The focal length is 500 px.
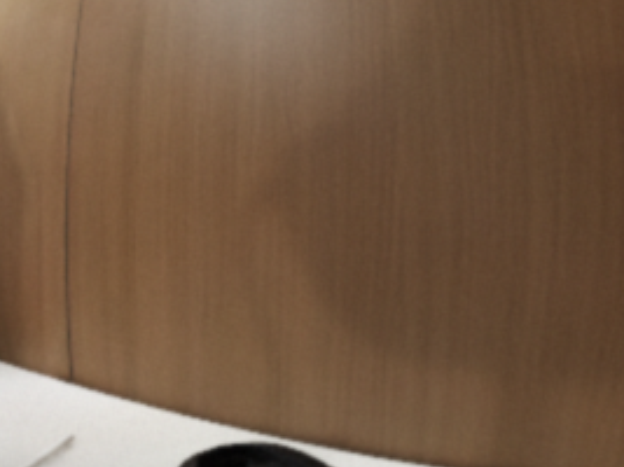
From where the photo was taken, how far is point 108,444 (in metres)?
0.427

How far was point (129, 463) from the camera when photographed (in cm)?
39.1

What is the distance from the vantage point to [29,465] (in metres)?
0.346

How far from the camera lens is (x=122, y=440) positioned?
1.449 feet

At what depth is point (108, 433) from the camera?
456 millimetres

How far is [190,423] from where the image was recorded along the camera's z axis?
0.502m

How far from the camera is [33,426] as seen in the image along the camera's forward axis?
0.450 meters

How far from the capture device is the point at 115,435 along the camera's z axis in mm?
452

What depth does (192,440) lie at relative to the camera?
18.01 inches

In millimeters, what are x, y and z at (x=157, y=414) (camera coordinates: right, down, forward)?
(-174, 203, 524)
